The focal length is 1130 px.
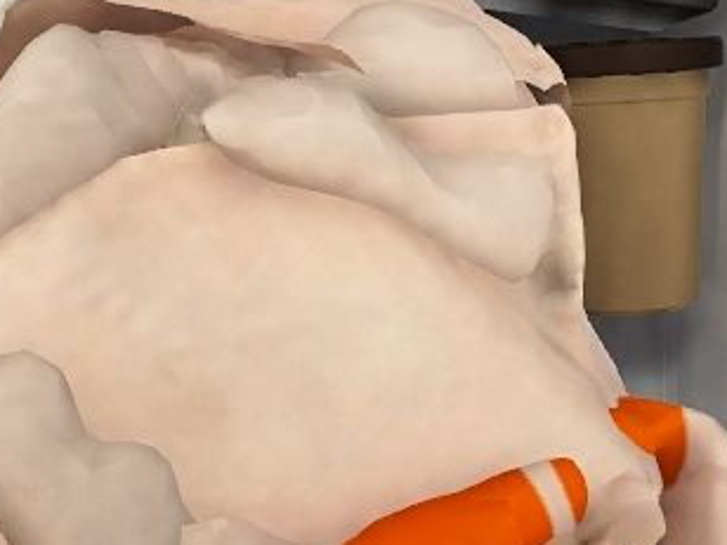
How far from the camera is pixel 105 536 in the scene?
143 millimetres

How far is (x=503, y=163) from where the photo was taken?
177mm

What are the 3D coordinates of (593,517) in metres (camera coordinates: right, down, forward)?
(0.031, 0.033, 0.165)

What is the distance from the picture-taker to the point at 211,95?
17.0cm

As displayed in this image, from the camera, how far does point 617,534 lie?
0.161 m

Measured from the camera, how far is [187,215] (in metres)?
0.157

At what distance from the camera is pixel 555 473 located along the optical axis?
16.4cm

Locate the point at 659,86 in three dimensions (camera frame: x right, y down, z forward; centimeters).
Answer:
(5.8, -3.7, 22.9)

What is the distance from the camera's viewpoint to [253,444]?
153mm

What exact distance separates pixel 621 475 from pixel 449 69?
64mm

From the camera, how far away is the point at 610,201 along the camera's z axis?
235 mm

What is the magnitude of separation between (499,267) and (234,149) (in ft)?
0.158

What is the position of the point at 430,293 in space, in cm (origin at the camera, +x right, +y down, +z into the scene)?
(0.9, 0.3, 16.7)

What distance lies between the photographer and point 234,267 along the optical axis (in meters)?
0.157
